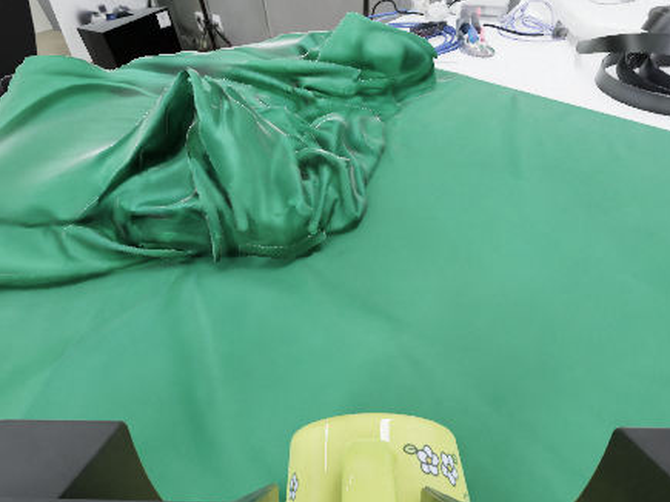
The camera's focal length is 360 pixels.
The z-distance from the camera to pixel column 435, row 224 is 355 mm.
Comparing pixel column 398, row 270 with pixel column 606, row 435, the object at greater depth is pixel column 398, row 270.
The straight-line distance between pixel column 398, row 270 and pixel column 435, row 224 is 70 mm.
